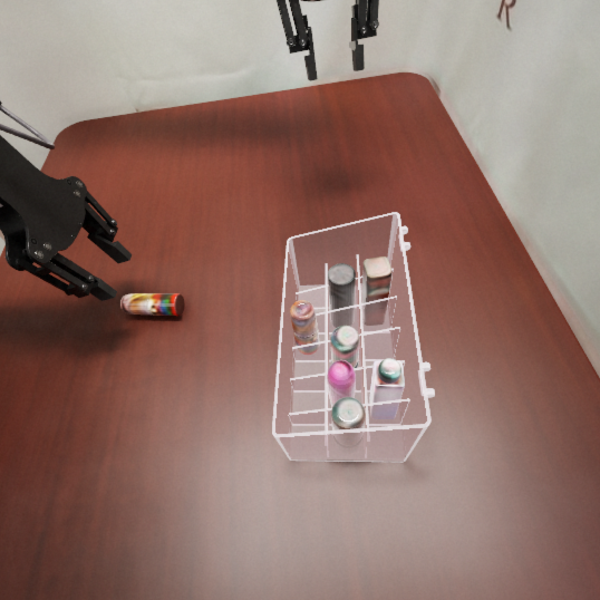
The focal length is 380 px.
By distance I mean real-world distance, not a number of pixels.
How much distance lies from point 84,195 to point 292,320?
0.205 m

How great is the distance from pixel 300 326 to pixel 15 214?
218mm

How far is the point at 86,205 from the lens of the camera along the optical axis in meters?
0.326

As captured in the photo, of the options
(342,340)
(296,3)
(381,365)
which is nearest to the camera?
(381,365)

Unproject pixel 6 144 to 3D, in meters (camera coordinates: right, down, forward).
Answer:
(-0.204, -0.108, 0.271)

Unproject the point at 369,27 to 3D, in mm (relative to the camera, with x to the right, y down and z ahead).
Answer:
(61, -235, 341)

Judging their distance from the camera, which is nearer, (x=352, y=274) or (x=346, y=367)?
(x=346, y=367)

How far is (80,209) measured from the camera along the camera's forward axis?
31.8 centimetres

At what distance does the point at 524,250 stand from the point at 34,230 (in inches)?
17.24

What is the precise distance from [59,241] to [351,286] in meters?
0.228

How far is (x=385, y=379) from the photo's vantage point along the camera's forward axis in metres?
0.246

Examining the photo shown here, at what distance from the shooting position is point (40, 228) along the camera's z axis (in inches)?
11.04

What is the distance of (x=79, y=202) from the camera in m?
0.318

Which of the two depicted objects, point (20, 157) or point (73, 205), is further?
point (73, 205)

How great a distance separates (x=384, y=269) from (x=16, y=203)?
26.8 cm

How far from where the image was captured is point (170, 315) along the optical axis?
1.247ft

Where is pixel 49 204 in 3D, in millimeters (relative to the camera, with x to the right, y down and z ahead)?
(-189, -71, 292)

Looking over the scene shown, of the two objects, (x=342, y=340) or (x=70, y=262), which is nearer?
(x=342, y=340)

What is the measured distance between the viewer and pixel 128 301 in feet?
1.245

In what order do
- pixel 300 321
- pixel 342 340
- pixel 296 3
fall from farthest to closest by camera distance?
pixel 296 3 → pixel 300 321 → pixel 342 340

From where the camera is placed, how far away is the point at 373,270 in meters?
0.300

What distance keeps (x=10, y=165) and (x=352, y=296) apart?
267 millimetres

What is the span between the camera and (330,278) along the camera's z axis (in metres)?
0.305
